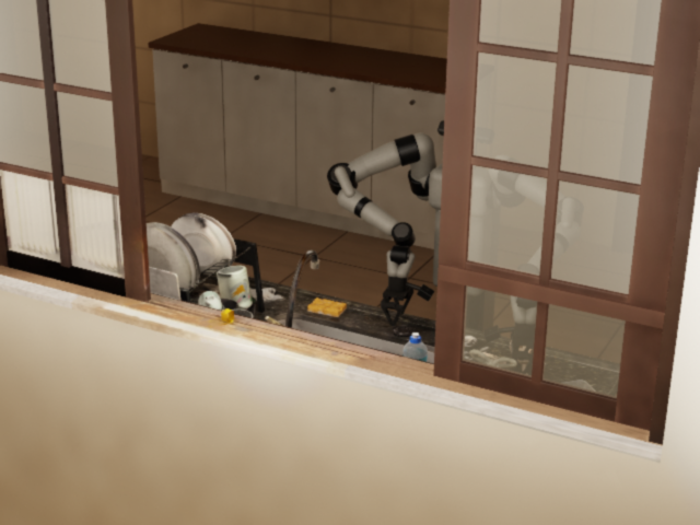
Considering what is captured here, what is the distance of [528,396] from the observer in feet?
10.077

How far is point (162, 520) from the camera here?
3.708m

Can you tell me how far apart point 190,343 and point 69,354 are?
44.4 centimetres

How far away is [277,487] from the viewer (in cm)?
344.8

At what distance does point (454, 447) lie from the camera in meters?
3.124

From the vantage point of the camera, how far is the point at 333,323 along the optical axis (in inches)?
154.91

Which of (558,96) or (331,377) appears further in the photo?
(331,377)

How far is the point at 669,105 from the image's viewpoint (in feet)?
8.683

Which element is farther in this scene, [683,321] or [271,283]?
[271,283]

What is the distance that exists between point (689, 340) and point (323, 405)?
983mm

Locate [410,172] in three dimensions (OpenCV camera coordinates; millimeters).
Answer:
(193, -287, 4034)

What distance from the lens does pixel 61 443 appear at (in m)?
3.787

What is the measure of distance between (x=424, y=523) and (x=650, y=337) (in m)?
0.799

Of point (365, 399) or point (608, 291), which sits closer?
point (608, 291)

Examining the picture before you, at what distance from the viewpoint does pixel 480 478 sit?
312.2cm

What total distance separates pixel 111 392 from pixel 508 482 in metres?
1.195

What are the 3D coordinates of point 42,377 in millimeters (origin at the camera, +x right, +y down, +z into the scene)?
(-902, 338, 3720)
